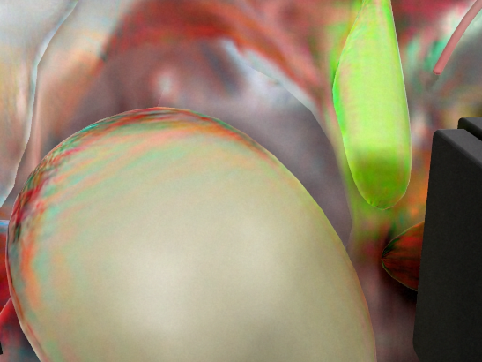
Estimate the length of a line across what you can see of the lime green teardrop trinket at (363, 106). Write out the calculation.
Physical size ≈ 1.1 cm
Endpoints: (335, 110), (406, 100)
Apparent size = √((406 - 335)² + (110 - 100)²) = 72 px
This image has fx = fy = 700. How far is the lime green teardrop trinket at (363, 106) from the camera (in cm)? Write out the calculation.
Distance from the camera = focal length × physical size / apparent size = 700 × 1.1 / 72 = 10.7 cm
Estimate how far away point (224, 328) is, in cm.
7.8
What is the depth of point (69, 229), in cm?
8.1
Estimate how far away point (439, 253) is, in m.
0.075
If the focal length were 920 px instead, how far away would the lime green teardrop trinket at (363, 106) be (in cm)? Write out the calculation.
Distance from the camera = focal length × physical size / apparent size = 920 × 1.1 / 72 = 14.1 cm
